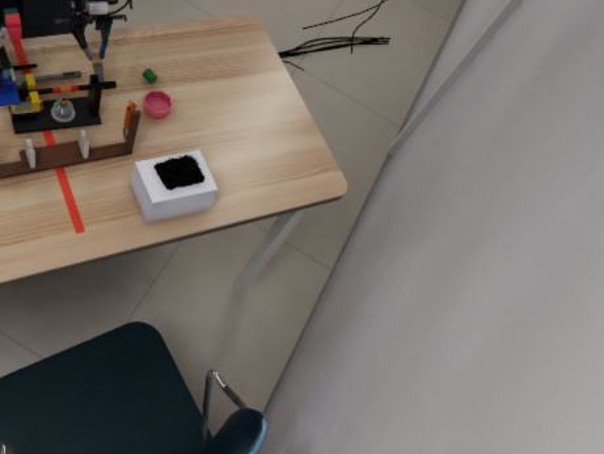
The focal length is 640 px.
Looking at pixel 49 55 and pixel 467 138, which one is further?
pixel 467 138

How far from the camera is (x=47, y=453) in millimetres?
1393

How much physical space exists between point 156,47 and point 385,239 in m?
0.80

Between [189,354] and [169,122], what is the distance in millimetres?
814

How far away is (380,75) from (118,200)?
1.82 m

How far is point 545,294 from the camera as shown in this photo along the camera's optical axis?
2.605ft

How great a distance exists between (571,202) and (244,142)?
2.825 feet

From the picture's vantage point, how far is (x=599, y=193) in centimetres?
82.0

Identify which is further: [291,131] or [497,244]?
[291,131]

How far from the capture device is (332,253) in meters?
2.37

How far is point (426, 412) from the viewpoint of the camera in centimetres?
90.6

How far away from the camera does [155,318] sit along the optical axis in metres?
2.01

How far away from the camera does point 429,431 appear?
2.837 feet

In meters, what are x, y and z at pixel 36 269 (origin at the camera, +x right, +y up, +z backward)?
(-0.533, -0.086, -1.226)

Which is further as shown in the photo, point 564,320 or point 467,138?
point 467,138

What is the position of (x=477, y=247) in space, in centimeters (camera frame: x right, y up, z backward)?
(28.3, -3.4, -110.1)

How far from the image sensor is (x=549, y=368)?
69.4cm
